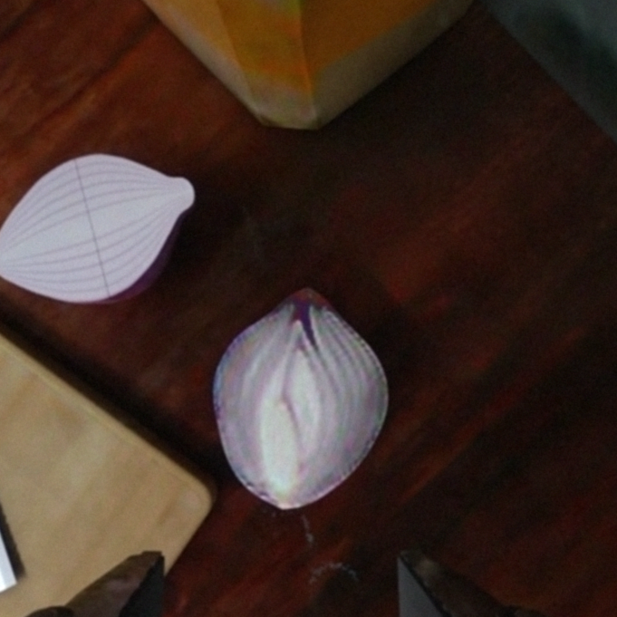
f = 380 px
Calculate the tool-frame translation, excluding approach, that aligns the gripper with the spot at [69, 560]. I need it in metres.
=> 0.11 metres to the left, 0.04 metres down
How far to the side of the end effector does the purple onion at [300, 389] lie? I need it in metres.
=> 0.01 metres to the right
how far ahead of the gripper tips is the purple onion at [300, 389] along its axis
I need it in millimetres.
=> 63 millimetres
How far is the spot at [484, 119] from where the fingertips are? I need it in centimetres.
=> 26 centimetres
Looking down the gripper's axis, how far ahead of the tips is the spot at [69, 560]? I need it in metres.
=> 0.09 metres
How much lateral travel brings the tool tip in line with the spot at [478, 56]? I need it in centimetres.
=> 12 centimetres to the right
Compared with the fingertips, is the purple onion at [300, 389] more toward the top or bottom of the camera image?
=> top
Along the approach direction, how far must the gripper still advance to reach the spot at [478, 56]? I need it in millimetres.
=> 84 millimetres
